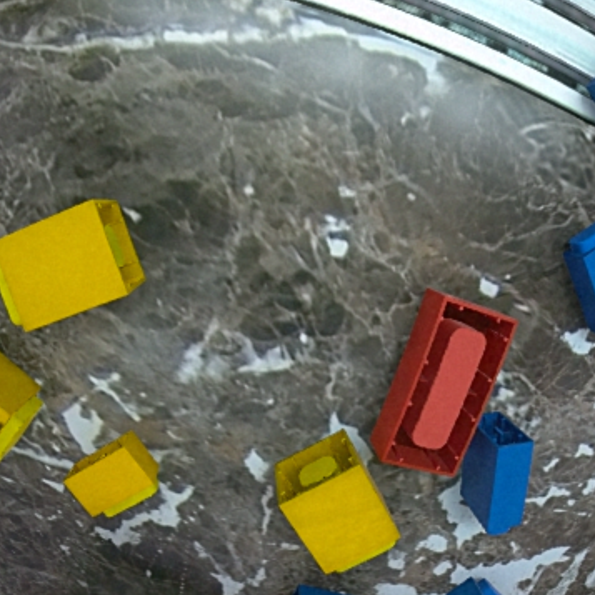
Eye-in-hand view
Going straight from the spot at pixel column 364, row 210 to the long red toy brick at column 449, row 330 covers 2.1 inches.
The picture puts the long red toy brick at column 449, row 330 at a depth of 7.3 inches.
The straight-line distance between the spot at pixel column 202, row 547 and the narrow blue toy brick at column 495, row 492 is 4.9 inches.
Along the camera's viewing axis, the narrow blue toy brick at column 495, row 492 is 7.2 inches out.
Looking through the camera, the spot at pixel column 202, row 547 is about 8.3 inches away.
